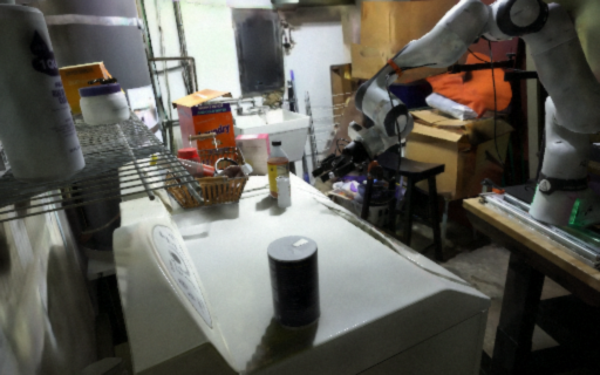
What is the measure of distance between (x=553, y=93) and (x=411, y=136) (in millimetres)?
1455

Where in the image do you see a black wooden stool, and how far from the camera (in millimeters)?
[417, 175], 2048 millimeters

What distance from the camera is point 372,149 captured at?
1107 mm

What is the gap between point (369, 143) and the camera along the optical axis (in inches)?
43.39

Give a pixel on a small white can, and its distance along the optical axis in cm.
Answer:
(280, 185), 108.9 cm

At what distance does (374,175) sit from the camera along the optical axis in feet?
3.73

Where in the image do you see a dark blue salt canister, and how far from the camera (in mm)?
[300,287], 592 mm

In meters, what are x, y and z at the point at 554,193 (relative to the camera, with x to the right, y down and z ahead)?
(0.757, 0.019, 1.080)

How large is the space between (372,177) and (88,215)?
4.982 feet

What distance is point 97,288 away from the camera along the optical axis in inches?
92.66

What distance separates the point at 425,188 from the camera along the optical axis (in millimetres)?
2459

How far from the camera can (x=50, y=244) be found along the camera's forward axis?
1.27m

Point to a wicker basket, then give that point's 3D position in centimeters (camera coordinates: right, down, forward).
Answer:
(177, 198), at (-37.8, 3.4, 112.4)

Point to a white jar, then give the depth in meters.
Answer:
(114, 103), 0.837 meters

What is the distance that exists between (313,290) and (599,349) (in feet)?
4.27

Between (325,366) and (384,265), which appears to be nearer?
(325,366)

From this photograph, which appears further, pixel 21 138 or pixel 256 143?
pixel 256 143

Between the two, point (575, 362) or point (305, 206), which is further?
point (575, 362)

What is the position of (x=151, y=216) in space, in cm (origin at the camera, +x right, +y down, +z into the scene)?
(-37.5, 7.3, 92.0)

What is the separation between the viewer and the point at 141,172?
476 millimetres

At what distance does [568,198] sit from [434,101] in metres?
1.47

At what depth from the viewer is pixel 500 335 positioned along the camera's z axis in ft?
4.32
